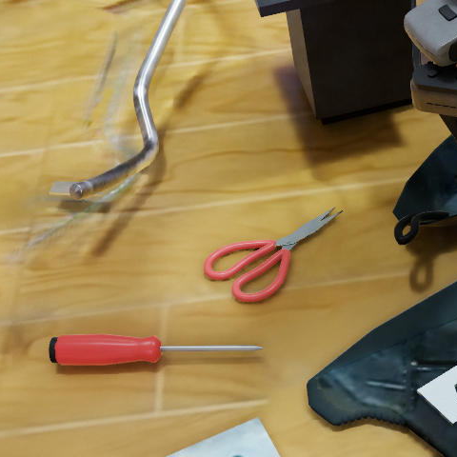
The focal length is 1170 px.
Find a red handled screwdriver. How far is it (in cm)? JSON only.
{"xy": [120, 347], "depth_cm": 111.1}
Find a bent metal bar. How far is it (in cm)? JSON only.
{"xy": [129, 170], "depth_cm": 129.3}
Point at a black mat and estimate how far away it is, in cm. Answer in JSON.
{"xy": [427, 332], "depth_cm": 109.0}
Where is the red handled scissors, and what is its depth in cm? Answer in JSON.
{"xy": [268, 248], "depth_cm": 121.9}
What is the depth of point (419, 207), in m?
1.218
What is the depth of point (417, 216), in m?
1.158
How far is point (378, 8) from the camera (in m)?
1.297
